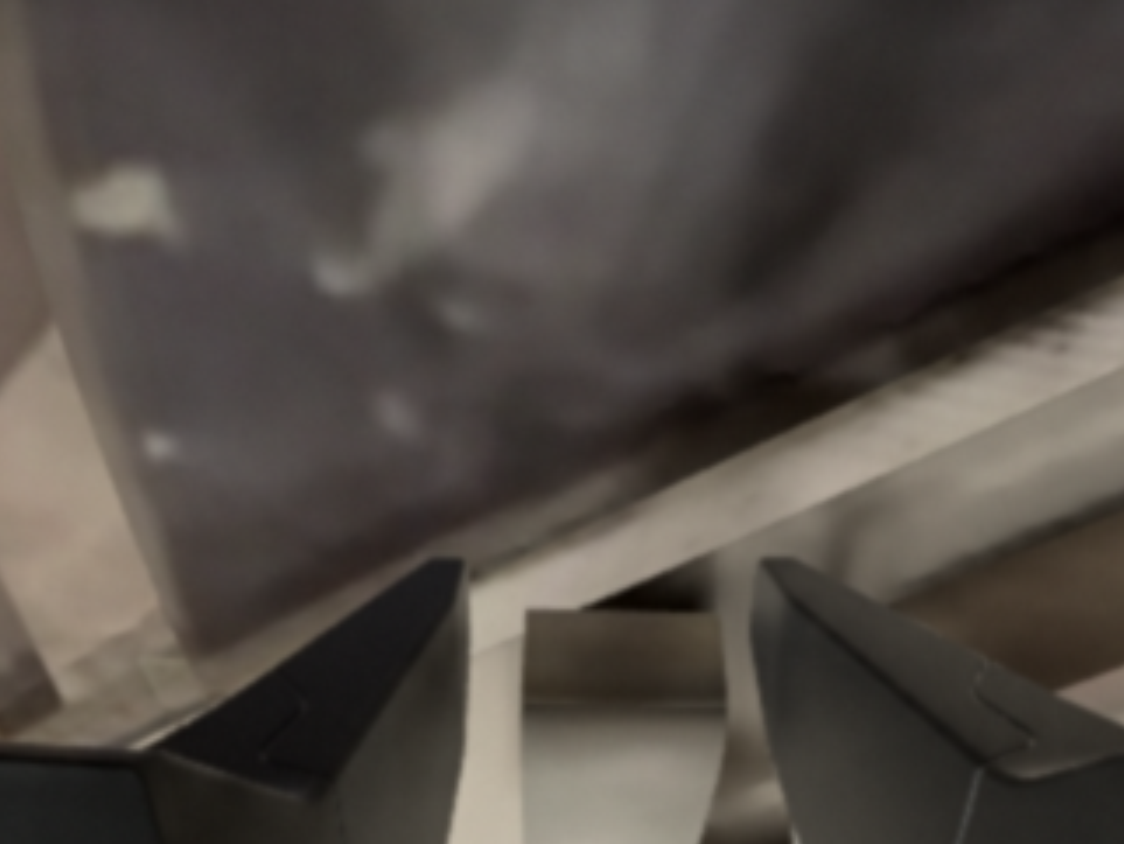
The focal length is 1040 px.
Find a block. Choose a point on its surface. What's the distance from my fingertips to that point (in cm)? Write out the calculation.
Where the fingertips would meet: pixel (611, 605), depth ≈ 11.3 cm
Block: pixel (635, 800), depth ≈ 12.3 cm
Forward = object depth - fingertip depth = 12.3 - 11.3 = 1.0 cm
Right of the fingertips ≈ 0.3 cm
Down from the fingertips ≈ 2.4 cm
Total distance = √(forward² + right² + down²) = √(1.0² + 0.3² + 2.4²) = 2.6 cm
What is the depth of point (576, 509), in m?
0.135
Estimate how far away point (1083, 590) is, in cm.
11.4
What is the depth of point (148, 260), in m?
0.104
